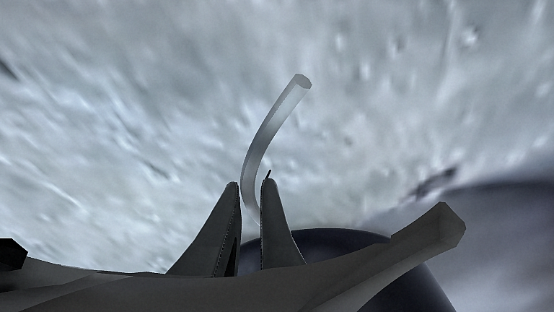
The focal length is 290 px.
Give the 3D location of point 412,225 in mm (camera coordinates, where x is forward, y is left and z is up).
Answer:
(16, -7, -4)

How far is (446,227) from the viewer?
1.6 centimetres

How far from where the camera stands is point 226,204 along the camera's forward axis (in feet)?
0.31

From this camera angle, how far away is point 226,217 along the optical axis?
0.09m

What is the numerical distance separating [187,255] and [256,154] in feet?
0.11

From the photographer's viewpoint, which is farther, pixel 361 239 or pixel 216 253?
pixel 361 239

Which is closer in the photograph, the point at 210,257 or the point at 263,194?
the point at 210,257

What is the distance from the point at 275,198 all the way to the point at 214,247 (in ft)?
0.09

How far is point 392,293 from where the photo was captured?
21.8cm

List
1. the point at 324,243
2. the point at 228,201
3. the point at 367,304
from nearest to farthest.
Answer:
the point at 228,201 → the point at 367,304 → the point at 324,243

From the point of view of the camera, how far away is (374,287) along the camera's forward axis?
16mm

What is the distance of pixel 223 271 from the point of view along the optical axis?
7.8cm

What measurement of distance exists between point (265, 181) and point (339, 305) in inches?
3.51

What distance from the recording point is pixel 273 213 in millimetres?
88

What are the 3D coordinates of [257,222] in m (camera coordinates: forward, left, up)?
(0.128, 0.009, -0.029)

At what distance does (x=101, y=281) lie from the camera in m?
0.01

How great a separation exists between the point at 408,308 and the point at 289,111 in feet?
0.67

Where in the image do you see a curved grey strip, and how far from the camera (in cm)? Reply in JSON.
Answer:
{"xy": [249, 175], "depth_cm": 9.8}
